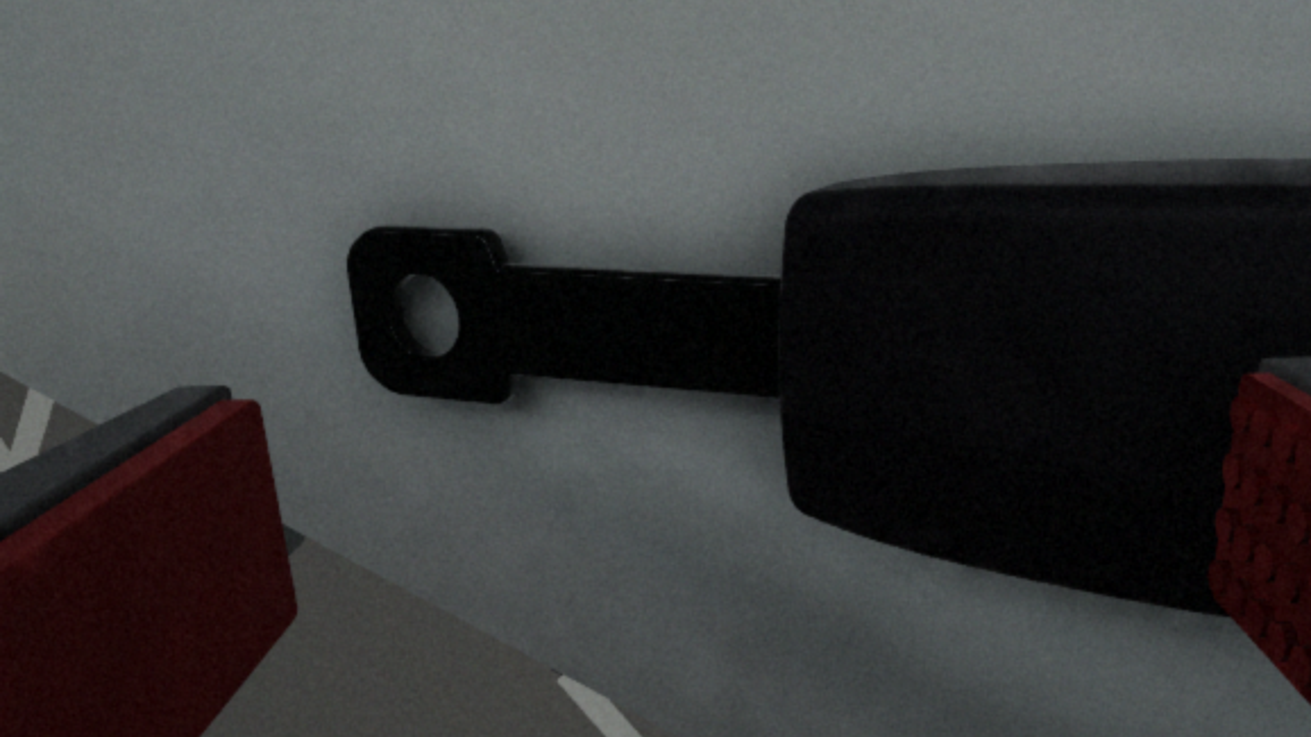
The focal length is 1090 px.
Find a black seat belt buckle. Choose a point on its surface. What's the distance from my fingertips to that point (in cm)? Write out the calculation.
Where the fingertips would meet: pixel (743, 450), depth ≈ 11.1 cm
Black seat belt buckle: pixel (1035, 370), depth ≈ 12.4 cm
Forward = object depth − fingertip depth = 12.4 − 11.1 = 1.3 cm
Right of the fingertips ≈ 3.4 cm
Down from the fingertips ≈ -0.9 cm
Distance = √(forward² + right² + down²) = √(1.3² + 3.4² + (-0.9)²) = 3.7 cm
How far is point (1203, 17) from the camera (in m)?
0.134
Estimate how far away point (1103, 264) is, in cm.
11.8
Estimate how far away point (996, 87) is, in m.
0.145
